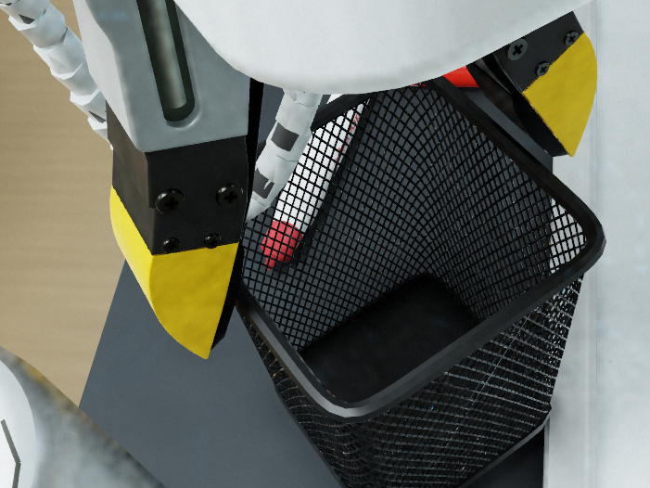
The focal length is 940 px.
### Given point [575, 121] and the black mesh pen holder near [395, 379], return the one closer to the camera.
point [575, 121]

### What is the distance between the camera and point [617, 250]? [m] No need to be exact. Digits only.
0.35

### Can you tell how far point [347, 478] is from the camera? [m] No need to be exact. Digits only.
0.28

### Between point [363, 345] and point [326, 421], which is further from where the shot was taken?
point [363, 345]

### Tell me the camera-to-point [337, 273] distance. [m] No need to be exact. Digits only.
0.38

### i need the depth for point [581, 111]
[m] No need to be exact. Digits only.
0.23

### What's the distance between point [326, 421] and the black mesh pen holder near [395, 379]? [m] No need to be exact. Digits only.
0.09

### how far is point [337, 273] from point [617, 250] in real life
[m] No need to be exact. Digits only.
0.11

